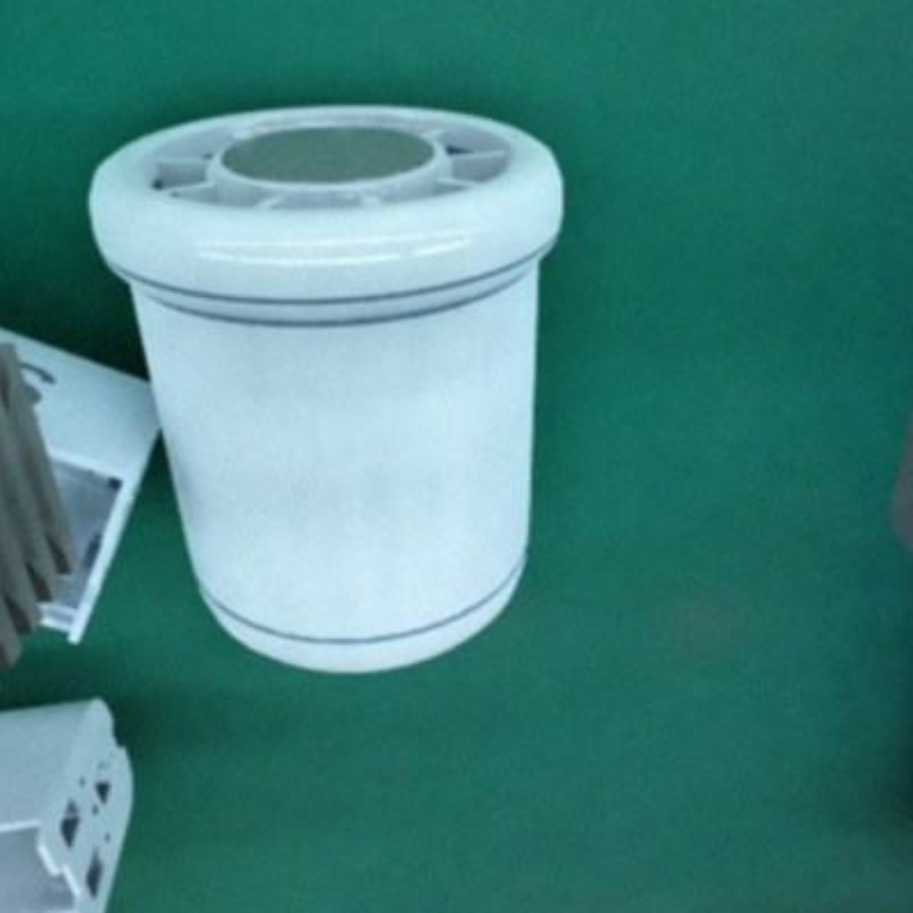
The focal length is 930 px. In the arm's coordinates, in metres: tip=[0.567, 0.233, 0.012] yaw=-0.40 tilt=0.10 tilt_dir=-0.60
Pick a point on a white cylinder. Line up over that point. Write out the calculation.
White cylinder: at (364, 371)
Going straight down, the gripper lands at: (446, 313)
Gap right in the image ≈ -0.010 m
Gap up in the image ≈ -0.005 m
Image right, in the arm's axes = (cos(yaw), sin(yaw)) = (cos(-0.40), sin(-0.40)) = (0.921, -0.389)
Image up, in the arm's axes = (-sin(yaw), cos(yaw)) = (0.389, 0.921)
Move = gap right × image right + gap up × image up = -0.010 × (0.921, -0.389) + (-0.005) × (0.389, 0.921) = (-0.011, -0.001) m
Target = tip + move = (0.567, 0.233) + (-0.011, -0.001) = (0.556, 0.232) m
Distance to move = √((-0.011)² + (-0.001)²) = 0.011 m
Lined up before the move (within 0.02 m)? 0.011 < 0.02, so yes
